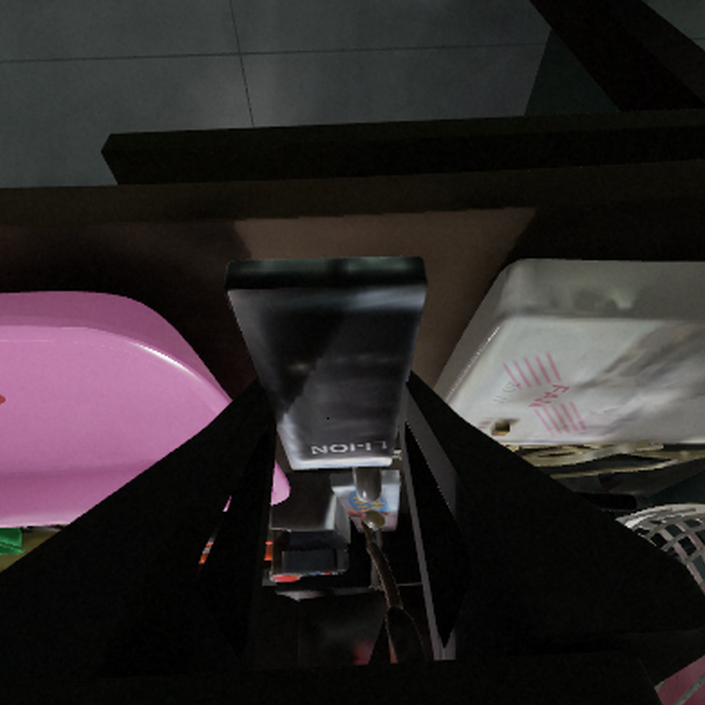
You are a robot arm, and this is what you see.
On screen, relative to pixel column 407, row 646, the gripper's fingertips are higher.
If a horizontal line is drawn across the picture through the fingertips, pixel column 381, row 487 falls below it.
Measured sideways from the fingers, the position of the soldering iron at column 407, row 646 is 4 centimeters right.
